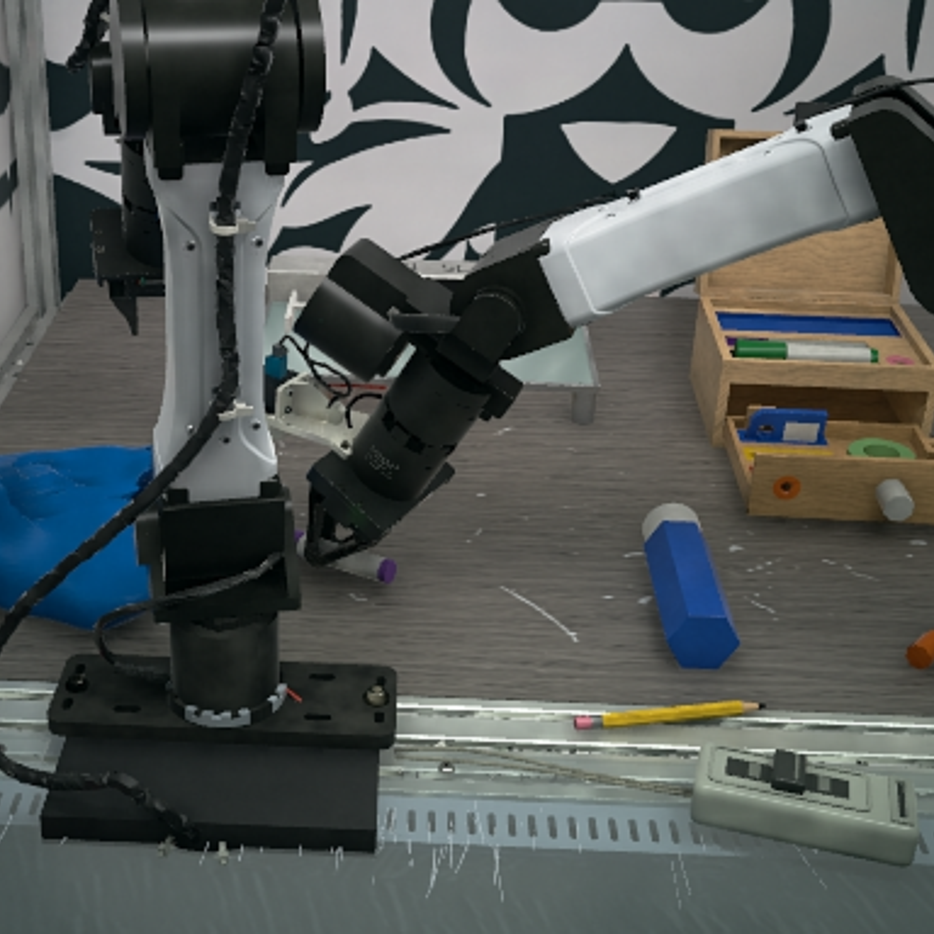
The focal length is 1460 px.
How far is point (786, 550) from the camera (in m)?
1.061
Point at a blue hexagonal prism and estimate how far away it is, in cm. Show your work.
Location: (670, 548)
Edge pixels: (657, 604), (721, 585)
Size in the image = sqrt((721 - 657)**2 + (604 - 585)**2) = 67 px
Real size ~ 4.3 cm
Distance = focal length * real size / size in the image = 1460 * 4.3 / 67 = 93.7 cm
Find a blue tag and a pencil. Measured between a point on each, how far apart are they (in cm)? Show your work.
Blue tag: at (786, 429), depth ~ 116.1 cm
Pencil: at (631, 716), depth ~ 87.3 cm
Offset in the image plane ~ 25.6 cm
Depth offset = 116.1 - 87.3 = 28.8 cm
Straight-line distance = sqrt(offset in the image plane**2 + depth offset**2) = sqrt(25.6**2 + 28.8**2) = 38.5 cm
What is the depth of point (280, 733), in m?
0.824
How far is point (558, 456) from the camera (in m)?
1.193
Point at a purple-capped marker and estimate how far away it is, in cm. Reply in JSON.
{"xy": [385, 565], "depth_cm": 99.6}
